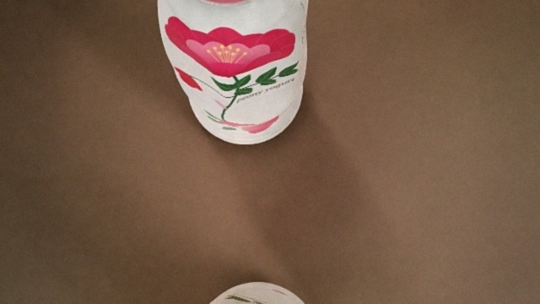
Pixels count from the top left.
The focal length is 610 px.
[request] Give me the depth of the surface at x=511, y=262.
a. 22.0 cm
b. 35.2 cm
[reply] b
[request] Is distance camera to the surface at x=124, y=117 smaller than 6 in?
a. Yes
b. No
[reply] b
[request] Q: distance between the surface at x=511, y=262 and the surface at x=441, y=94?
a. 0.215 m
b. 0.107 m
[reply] b
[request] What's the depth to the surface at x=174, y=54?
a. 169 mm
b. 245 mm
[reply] b
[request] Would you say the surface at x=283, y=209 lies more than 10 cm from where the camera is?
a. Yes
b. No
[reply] a
